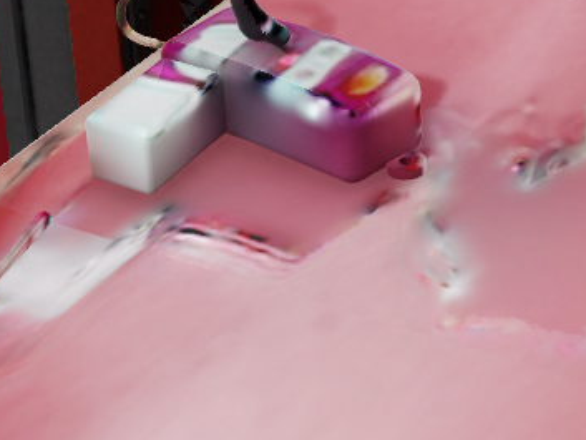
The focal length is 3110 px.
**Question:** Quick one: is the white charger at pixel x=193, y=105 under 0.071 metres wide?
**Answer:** yep

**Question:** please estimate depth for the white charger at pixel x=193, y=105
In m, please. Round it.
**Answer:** around 1.2 metres

